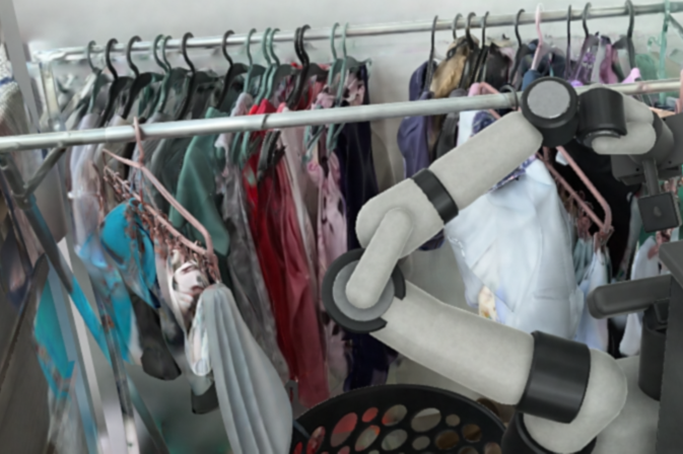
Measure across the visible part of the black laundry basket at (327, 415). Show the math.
Real size ~ 34.6 cm
Opposite edges: (297, 418), (498, 418)
Apparent size = 498 - 297 = 201 px
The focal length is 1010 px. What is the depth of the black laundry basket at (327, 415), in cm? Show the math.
Distance from the camera = focal length * real size / apparent size = 1010 * 34.6 / 201 = 173.9 cm
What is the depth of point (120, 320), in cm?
181.7
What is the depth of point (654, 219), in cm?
116.0
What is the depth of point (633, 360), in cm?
121.1
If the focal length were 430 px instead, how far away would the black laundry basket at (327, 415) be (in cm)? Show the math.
Distance from the camera = focal length * real size / apparent size = 430 * 34.6 / 201 = 74.0 cm
